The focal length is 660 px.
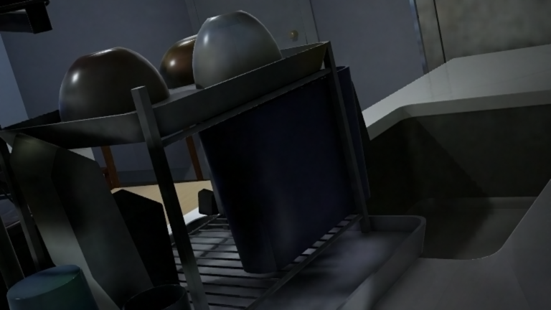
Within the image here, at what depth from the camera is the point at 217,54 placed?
650 mm

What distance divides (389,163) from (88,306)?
1.029 metres

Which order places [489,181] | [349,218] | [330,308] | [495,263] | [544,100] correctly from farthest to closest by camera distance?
1. [489,181]
2. [544,100]
3. [349,218]
4. [495,263]
5. [330,308]

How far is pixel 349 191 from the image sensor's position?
2.525 feet

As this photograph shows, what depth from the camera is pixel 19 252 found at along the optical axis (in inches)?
49.25

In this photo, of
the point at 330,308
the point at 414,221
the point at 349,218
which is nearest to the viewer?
the point at 330,308

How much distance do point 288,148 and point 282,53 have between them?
0.140 m

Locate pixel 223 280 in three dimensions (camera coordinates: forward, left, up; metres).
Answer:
(0.737, 0.058, -0.140)

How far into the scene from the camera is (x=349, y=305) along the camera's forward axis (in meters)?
0.588

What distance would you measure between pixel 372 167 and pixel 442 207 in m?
0.240

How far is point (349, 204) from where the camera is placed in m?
0.770

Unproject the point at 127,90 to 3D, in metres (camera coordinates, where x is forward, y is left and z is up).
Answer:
(0.629, 0.140, 0.061)

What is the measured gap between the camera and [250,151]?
0.629m

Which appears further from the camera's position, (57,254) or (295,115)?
(295,115)

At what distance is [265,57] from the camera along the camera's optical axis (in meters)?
0.657

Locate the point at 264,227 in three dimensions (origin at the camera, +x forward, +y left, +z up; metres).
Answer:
(0.649, 0.011, -0.071)

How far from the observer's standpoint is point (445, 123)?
1.481 m

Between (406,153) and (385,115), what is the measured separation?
12.6cm

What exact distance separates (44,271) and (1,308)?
779 mm

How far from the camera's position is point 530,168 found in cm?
140.1

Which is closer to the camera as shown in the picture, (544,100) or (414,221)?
(414,221)

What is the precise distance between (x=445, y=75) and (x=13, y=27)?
4.018 ft

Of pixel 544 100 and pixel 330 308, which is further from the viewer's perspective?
pixel 544 100
